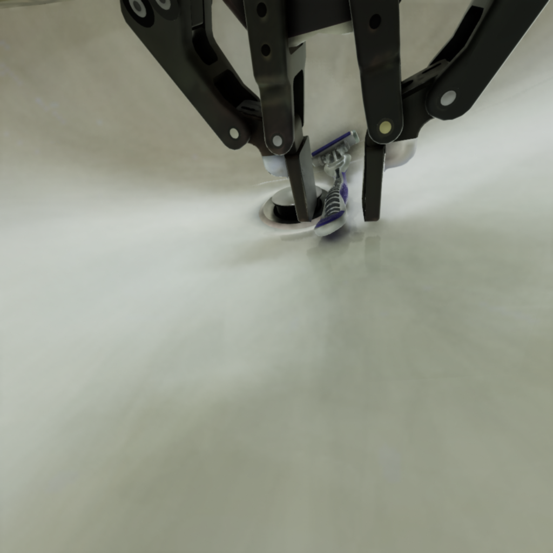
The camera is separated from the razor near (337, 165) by 198 mm.
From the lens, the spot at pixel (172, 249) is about 155 mm away.
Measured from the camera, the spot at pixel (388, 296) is 85 mm away.
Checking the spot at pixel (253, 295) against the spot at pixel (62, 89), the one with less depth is the spot at pixel (253, 295).
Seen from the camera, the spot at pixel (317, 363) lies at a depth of 72 mm.
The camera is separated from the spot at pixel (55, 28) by 153 mm.
